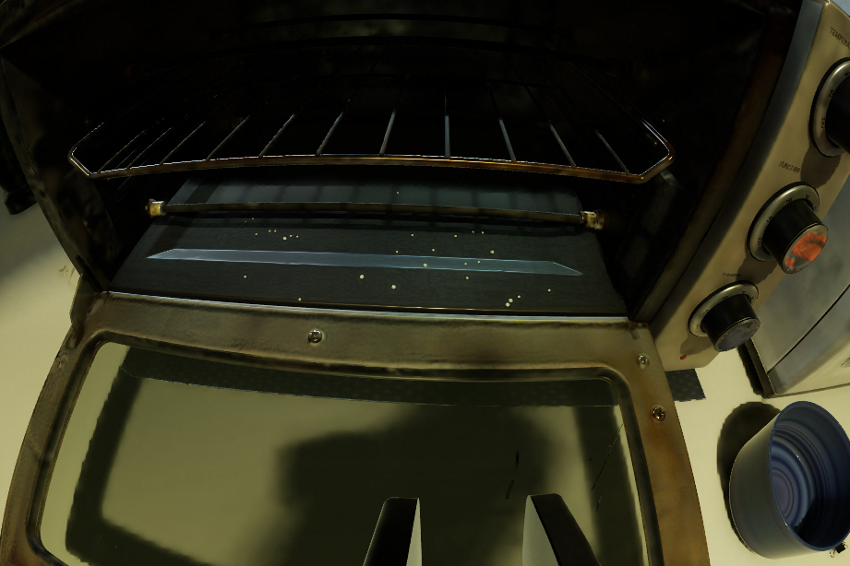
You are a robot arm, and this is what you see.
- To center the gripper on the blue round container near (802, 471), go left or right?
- In this image, the blue round container near (802, 471) sits on the gripper's right.
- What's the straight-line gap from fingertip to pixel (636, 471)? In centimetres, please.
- The gap from the gripper tips to pixel (636, 471) is around 10.9 centimetres.
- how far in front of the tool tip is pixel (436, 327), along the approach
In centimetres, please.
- In the pointing direction, the distance still to close between the jaws and pixel (436, 327) is 10.9 centimetres.
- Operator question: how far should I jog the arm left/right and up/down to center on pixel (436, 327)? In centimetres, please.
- For a straight-on approach to pixel (436, 327), shift the end effector 1.2 centimetres to the left and 3.5 centimetres up.
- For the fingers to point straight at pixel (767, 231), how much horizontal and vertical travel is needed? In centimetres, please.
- In its own frame, the gripper should go toward pixel (767, 231) by 13.1 centimetres to the right and 7.5 centimetres up.
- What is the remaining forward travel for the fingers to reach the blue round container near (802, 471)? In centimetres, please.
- Along where the gripper points, the separation between its tips and the blue round container near (802, 471) is 11.1 centimetres.
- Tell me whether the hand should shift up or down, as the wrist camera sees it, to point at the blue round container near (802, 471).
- In the wrist camera frame, the gripper points at the blue round container near (802, 471) by going down.
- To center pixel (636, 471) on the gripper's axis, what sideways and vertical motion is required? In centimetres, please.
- The in-plane displacement from the gripper axis to pixel (636, 471) amounts to 7.6 centimetres to the right and 2.9 centimetres down.
